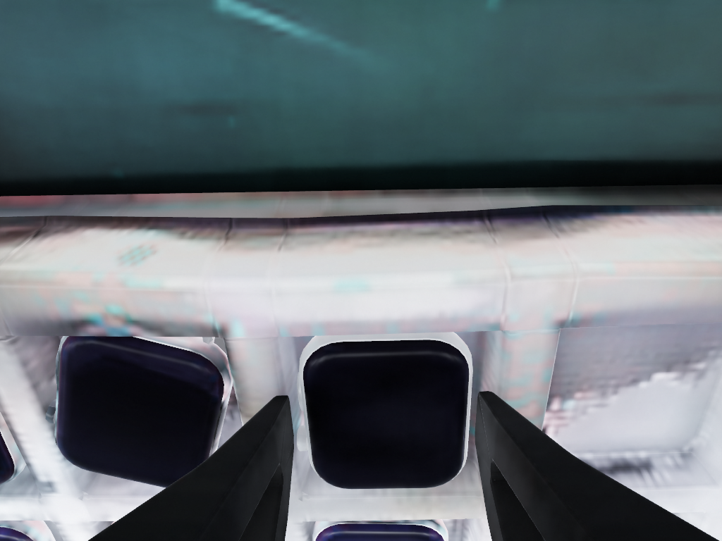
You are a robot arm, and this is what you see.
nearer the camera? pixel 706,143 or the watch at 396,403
The watch at 396,403 is nearer the lens.
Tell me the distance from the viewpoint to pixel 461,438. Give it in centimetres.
The camera is 11.6 cm from pixel 461,438.
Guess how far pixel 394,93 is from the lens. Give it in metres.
0.137 m.
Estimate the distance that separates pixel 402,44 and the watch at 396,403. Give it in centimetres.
About 8.9 cm apart.
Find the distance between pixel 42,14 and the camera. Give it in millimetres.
Roughly 130 mm from the viewpoint.
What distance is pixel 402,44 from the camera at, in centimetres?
Pixel 402,44 sits about 13.1 cm away.
